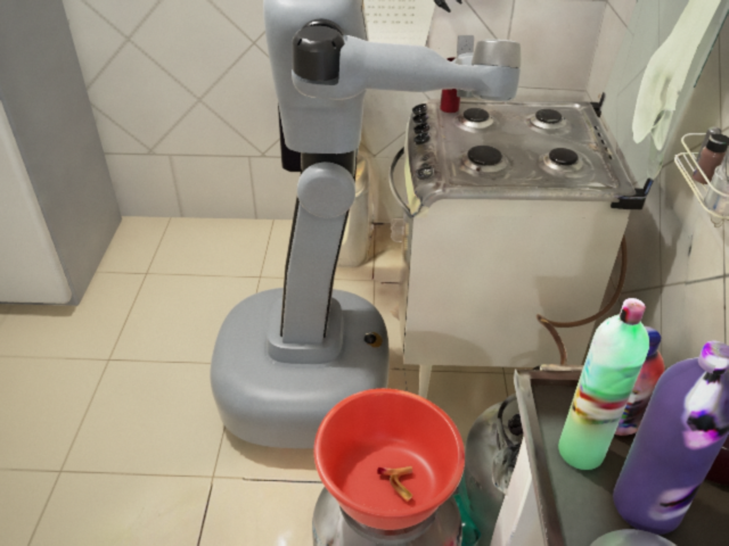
How far is the light green hanging towel at (696, 13) from where the picture was taken in m?

Looks like 1.52 metres.

Which is closer to the camera if you compare the pale green bottle at (624, 340) and the orange plastic basin at (432, 446)?

The pale green bottle is closest.

What is the Euclidean distance between the purple bottle at (702, 407) and the pale green bottle at (624, 340) in m?

It's about 0.12 metres.

how much further is the spot at pixel (267, 24) than the purple bottle at (702, 407) from the cam
I need it in m.

0.58 metres behind.

i need the depth for the spot at pixel (71, 126)
I need it in m.

Its depth is about 2.52 metres.

Give the depth of the spot at pixel (340, 348) relative to the camera. I need it in m.

Close to 2.07 metres.

Is the spot at pixel (337, 424) more than 2 metres from where the picture was taken? True or false?

False

